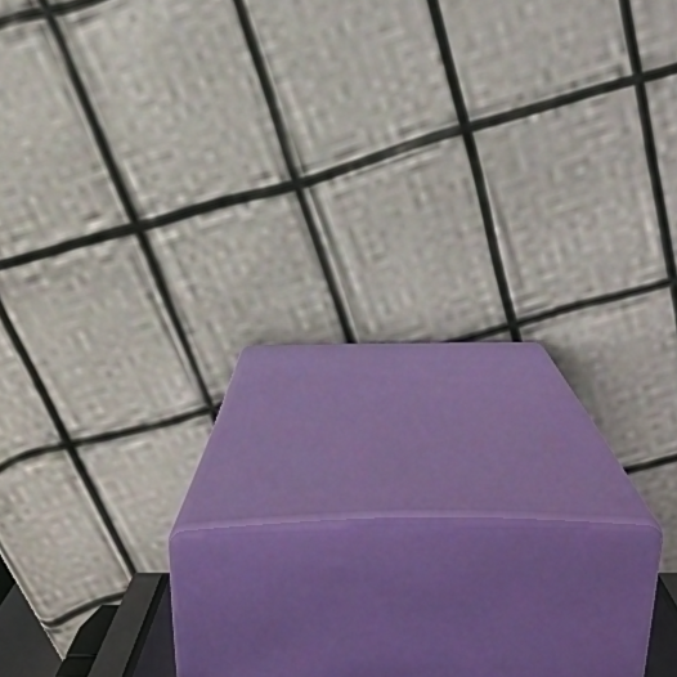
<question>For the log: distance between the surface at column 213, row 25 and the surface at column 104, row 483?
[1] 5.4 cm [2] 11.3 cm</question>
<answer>2</answer>
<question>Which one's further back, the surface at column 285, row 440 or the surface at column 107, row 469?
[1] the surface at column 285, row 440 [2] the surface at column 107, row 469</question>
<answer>2</answer>
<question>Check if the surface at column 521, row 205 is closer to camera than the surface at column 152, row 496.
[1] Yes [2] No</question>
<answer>1</answer>
